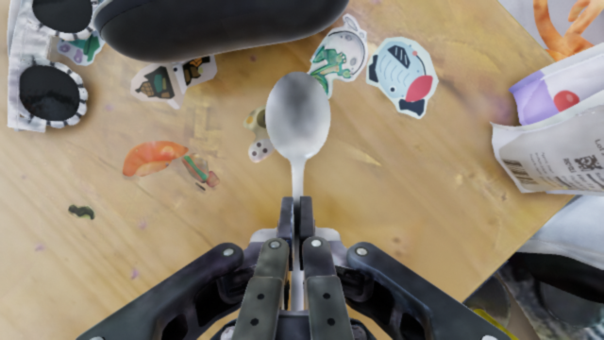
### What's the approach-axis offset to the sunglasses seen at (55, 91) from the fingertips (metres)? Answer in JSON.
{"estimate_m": 0.065}

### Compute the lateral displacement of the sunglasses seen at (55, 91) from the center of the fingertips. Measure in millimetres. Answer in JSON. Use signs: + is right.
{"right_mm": -174}

